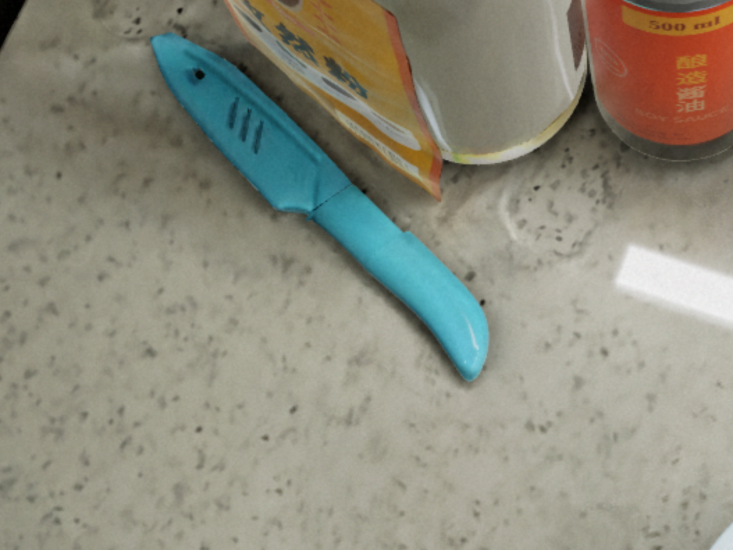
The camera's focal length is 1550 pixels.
How much distance lies between the blue knife near x=404, y=279 and the bottle near x=653, y=35, point to point? [millimetres]
Answer: 150 mm
How far off is the bottle near x=653, y=35 from whoever took this picture? [millimetres]
Answer: 487 mm
How far apart, point to point, are the surface at x=643, y=148 and the surface at x=687, y=482? [millimetres]
Answer: 126 mm
How far does the surface at x=70, y=330 lie from the point of view of this shot? [millimetres]
Answer: 623 mm
Find the distance between the blue knife near x=404, y=279 and the camera. [millimetres]
Answer: 590 mm
